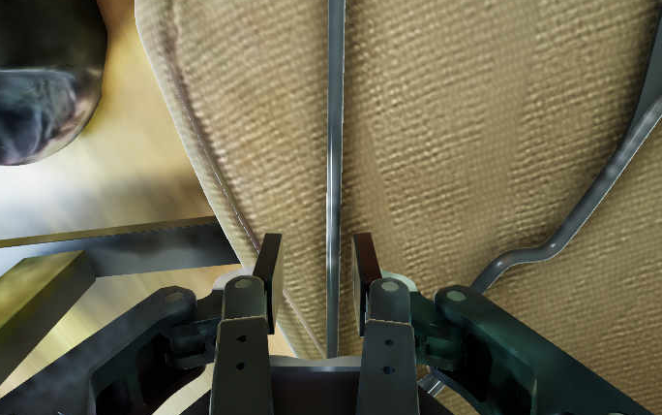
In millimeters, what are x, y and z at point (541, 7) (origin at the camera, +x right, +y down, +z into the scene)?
(75, -72, 154)

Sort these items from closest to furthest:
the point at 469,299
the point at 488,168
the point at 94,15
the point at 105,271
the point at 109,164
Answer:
the point at 469,299 → the point at 488,168 → the point at 94,15 → the point at 105,271 → the point at 109,164

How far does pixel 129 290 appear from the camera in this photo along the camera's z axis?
796mm

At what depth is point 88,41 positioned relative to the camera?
56.7cm

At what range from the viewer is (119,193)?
0.71 m

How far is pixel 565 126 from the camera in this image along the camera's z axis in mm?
169

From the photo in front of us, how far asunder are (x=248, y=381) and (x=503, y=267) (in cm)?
13.0

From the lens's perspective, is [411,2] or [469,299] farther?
[411,2]

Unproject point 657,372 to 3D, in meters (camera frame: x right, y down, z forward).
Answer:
(0.165, 0.084, 0.216)

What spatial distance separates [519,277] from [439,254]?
0.04 metres

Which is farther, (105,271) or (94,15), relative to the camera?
(105,271)

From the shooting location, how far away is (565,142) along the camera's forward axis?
17.1 centimetres

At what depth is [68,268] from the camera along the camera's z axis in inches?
22.83

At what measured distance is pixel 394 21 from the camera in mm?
156

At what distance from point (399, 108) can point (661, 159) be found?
11.0cm

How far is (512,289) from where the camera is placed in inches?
7.88

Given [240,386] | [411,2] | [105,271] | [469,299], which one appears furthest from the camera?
[105,271]

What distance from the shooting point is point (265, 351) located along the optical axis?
3.63 inches

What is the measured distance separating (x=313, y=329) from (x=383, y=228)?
0.217ft

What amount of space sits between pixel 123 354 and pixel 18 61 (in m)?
0.52

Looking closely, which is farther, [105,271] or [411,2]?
[105,271]

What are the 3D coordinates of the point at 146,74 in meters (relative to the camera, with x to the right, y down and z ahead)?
(-0.277, -0.200, 0.629)

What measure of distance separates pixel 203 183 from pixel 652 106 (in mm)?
182
